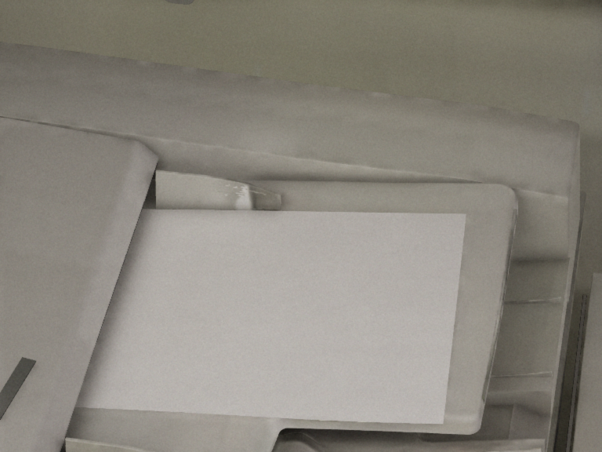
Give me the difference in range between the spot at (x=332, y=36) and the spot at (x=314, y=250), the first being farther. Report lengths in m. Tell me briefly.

Estimated 0.3 meters.

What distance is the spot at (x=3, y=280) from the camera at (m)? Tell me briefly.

Roughly 1.7 meters.

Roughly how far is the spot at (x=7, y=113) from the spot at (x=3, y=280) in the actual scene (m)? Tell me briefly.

Estimated: 0.2 meters.

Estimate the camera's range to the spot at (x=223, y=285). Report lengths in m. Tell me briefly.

Somewhere near 1.7 meters.

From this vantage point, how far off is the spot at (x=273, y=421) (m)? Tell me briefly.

1.6 meters from the camera.

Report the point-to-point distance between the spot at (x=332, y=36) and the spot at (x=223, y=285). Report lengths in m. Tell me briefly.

Estimated: 0.4 meters.

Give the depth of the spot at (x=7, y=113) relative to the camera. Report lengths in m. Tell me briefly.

That's 1.8 meters.

